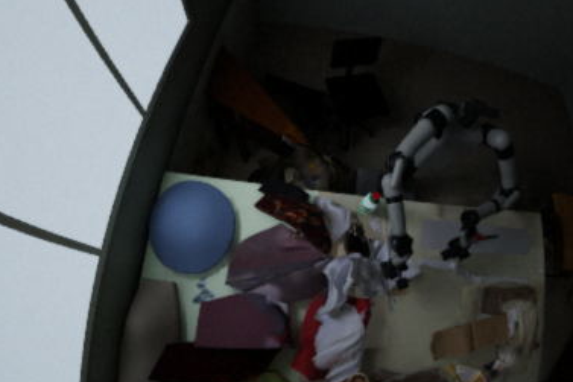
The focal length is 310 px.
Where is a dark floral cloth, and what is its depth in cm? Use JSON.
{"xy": [295, 209], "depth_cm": 133.1}
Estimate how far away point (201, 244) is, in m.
1.232
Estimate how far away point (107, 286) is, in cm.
103.6
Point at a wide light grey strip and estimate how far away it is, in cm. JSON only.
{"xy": [509, 236], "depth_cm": 131.2}
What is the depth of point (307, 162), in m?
1.873
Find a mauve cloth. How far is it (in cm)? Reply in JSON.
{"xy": [274, 323], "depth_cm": 105.9}
